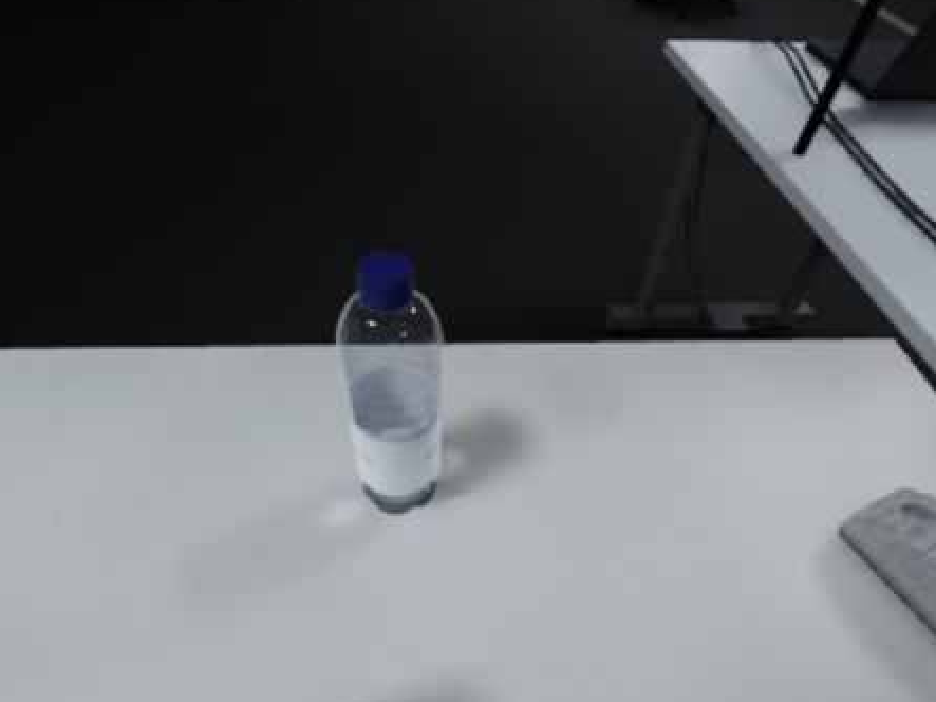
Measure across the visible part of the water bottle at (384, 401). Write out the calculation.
Physical size ≈ 5.8 cm
Edges: (347, 401), (441, 401)
Size in pixels = 441 - 347 = 94 px
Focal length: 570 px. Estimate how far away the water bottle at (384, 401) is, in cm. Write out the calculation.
Depth = focal length * physical size / size in pixels = 570 * 5.8 / 94 = 35.2 cm
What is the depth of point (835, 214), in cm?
73.4
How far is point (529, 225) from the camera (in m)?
2.02
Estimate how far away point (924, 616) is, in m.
0.41
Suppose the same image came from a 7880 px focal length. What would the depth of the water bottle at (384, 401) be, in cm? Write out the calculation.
Depth = focal length * physical size / size in pixels = 7880 * 5.8 / 94 = 486.2 cm
